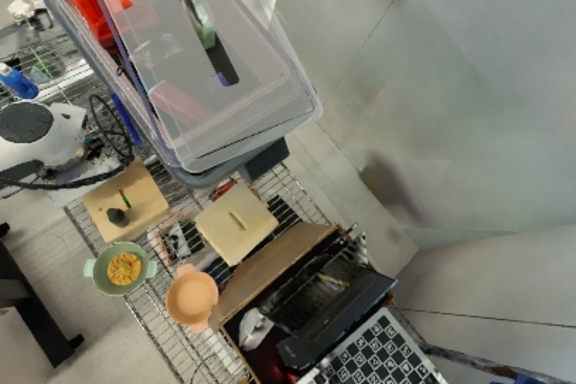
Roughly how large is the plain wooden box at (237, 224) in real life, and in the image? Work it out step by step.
Actual span ≈ 14.8 cm
Edge pixels: (216, 200), (255, 246)
Span in the image = √((255 − 216)² + (246 − 200)²) = 60 px
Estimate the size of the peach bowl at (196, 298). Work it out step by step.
Actual span ≈ 11.3 cm
Edge pixels: (168, 287), (210, 307)
Span in the image = √((210 − 168)² + (307 − 287)²) = 47 px
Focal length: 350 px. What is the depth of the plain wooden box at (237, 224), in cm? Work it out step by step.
Depth = focal length × actual span / span in the image = 350 × 14.8 / 60 = 86.3 cm
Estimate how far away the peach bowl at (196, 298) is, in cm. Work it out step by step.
Depth = focal length × actual span / span in the image = 350 × 11.3 / 47 = 84.1 cm
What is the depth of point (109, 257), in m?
0.83
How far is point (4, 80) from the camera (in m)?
0.85
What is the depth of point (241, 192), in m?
0.88
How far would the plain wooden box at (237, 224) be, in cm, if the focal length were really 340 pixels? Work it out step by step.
Depth = focal length × actual span / span in the image = 340 × 14.8 / 60 = 83.9 cm
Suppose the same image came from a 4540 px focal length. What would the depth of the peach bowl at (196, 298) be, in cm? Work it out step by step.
Depth = focal length × actual span / span in the image = 4540 × 11.3 / 47 = 1091.5 cm
